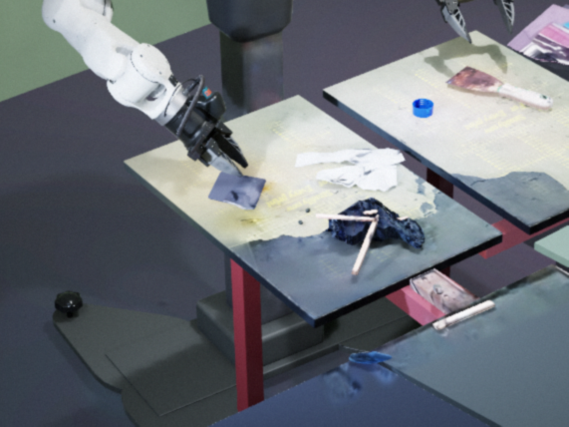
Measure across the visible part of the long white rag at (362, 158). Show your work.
Real size ≈ 19.5 cm
Endpoints: (297, 158), (403, 158)
Size in the image = 403 - 297 = 106 px
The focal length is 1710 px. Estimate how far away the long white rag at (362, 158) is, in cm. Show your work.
Depth = focal length · real size / size in the image = 1710 · 19.5 / 106 = 314.6 cm
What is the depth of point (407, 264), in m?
2.867
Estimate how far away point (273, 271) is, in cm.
286.3
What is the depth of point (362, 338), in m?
3.878
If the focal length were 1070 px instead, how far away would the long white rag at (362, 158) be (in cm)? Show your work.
Depth = focal length · real size / size in the image = 1070 · 19.5 / 106 = 196.8 cm
